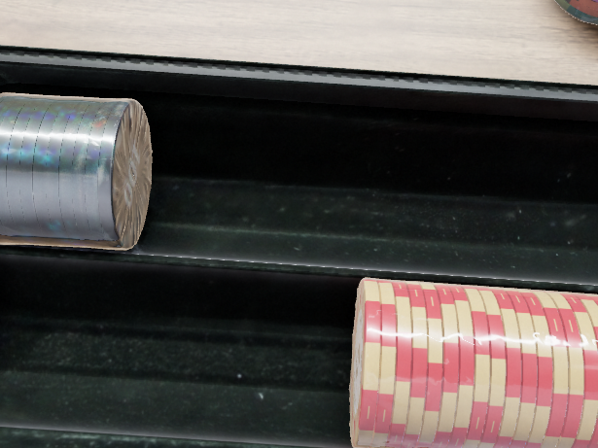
> What distance is the point at (x=365, y=112) from the camera at (millimeters)?
That's 185mm.
> Depth-wise, which is further back, the point at (x=377, y=44) or the point at (x=142, y=358)?
The point at (x=377, y=44).
> Say the depth of the point at (x=17, y=301). In millimeters, please.
Close to 188mm.
